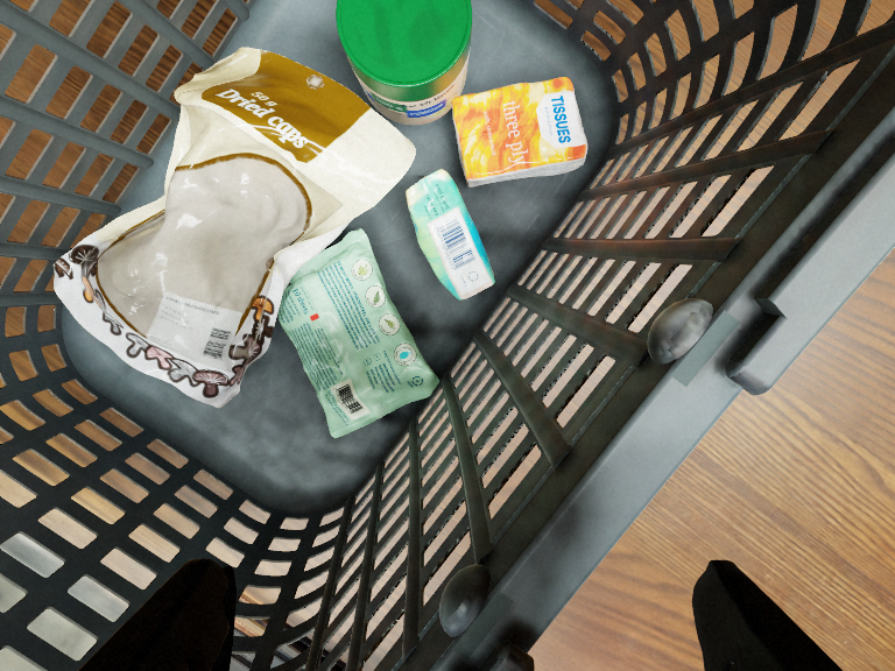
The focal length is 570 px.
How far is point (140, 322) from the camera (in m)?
0.314
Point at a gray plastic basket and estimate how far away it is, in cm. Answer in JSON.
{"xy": [811, 191], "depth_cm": 13.7}
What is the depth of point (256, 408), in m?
0.389
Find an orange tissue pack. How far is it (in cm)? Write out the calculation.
Pixel: (500, 134)
Endpoints: (456, 143), (581, 121)
Size in pixels = √((581 - 456)² + (143 - 121)²) = 127 px
Real size ≈ 7.5 cm
Depth = focal length × real size / size in pixels = 570 × 7.5 / 127 = 33.7 cm
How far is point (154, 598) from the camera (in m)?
0.092
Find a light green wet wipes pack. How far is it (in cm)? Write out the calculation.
Pixel: (357, 355)
Endpoints: (300, 358), (397, 310)
Size in pixels = √((397 - 300)² + (358 - 310)²) = 108 px
Real size ≈ 6.9 cm
Depth = focal length × real size / size in pixels = 570 × 6.9 / 108 = 36.4 cm
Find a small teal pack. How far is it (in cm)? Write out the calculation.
Pixel: (429, 199)
Endpoints: (420, 178), (474, 294)
Size in pixels = √((474 - 420)² + (294 - 178)²) = 128 px
Real size ≈ 7.2 cm
Depth = focal length × real size / size in pixels = 570 × 7.2 / 128 = 32.1 cm
